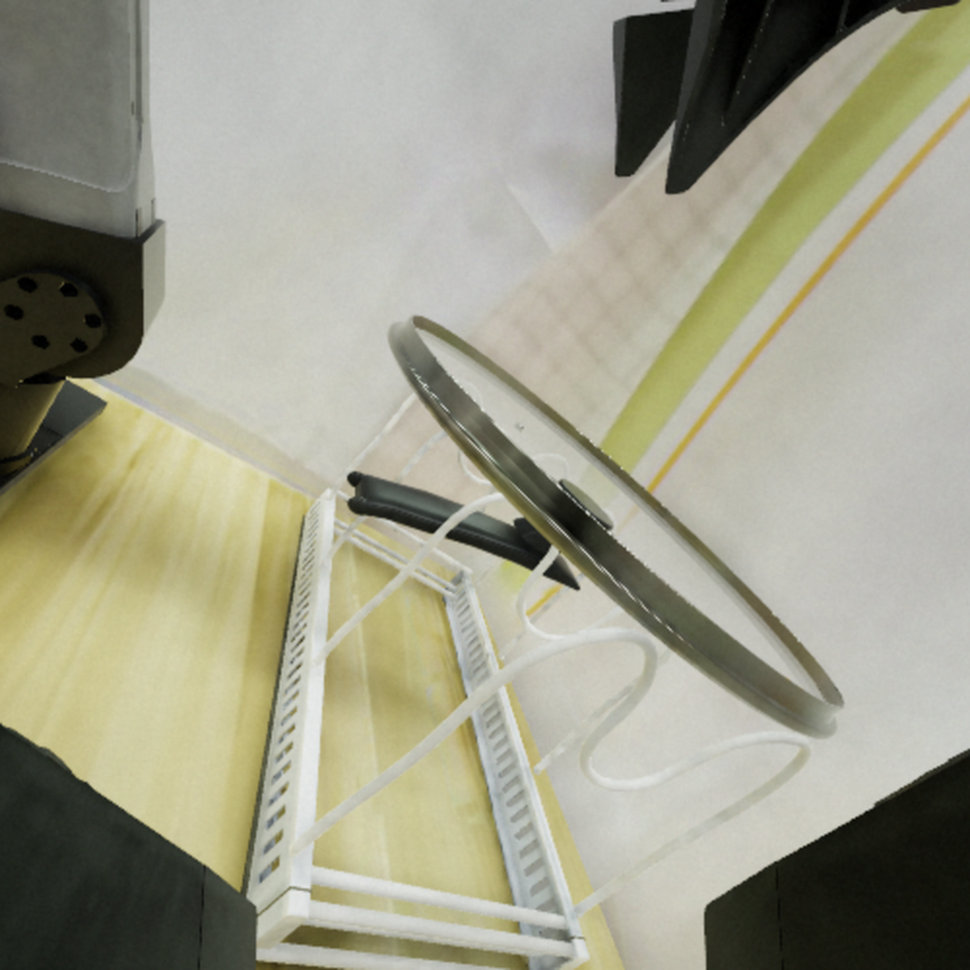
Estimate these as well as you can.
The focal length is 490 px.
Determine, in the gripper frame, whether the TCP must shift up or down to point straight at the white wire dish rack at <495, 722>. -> down
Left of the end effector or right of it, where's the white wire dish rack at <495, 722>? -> right
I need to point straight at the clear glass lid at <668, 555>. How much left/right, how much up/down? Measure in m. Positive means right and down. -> 0.148, -0.038
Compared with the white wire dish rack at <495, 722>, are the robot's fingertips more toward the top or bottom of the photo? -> bottom
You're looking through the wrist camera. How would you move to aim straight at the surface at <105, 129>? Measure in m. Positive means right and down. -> -0.137, -0.202
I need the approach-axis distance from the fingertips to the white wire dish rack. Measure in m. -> 0.341
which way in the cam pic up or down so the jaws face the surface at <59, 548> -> up
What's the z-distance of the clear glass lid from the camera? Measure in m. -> 0.345
